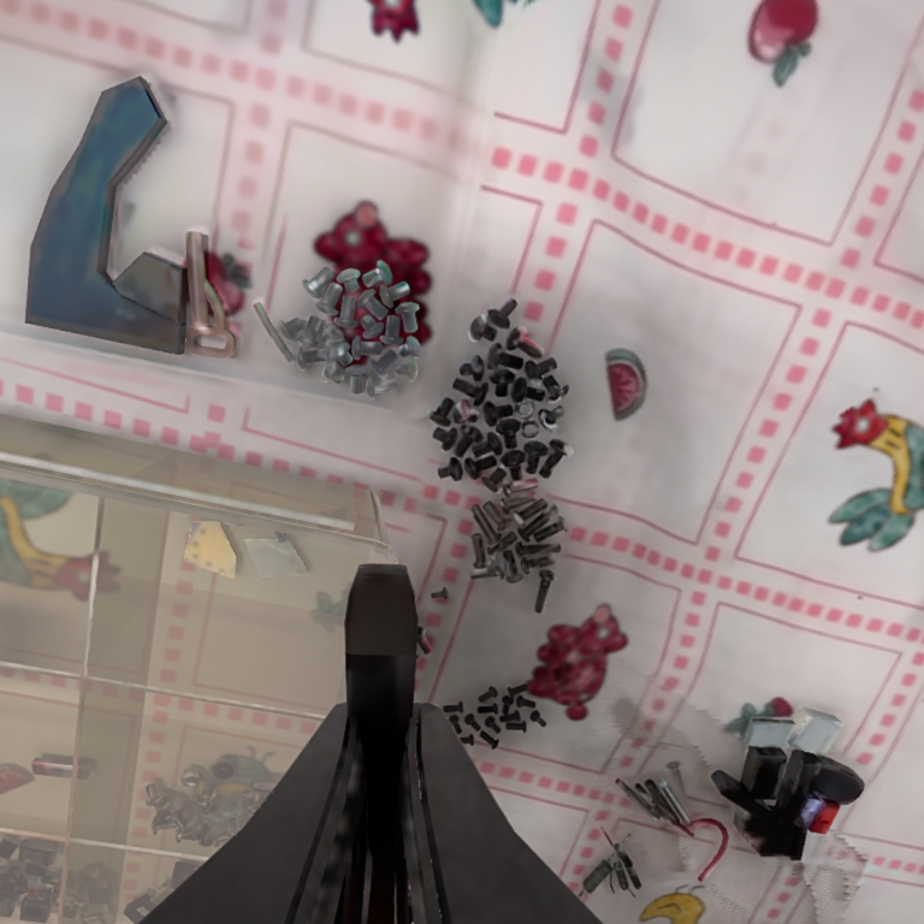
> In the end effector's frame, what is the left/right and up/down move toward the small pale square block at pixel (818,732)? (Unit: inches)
right: 5.1 inches, then down: 2.8 inches
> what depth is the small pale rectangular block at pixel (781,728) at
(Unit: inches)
7.6 inches
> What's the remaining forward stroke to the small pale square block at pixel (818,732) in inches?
2.9 inches
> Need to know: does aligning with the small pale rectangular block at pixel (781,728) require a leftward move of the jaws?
no
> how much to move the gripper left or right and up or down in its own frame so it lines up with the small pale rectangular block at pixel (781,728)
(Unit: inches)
right: 4.7 inches, then down: 2.8 inches
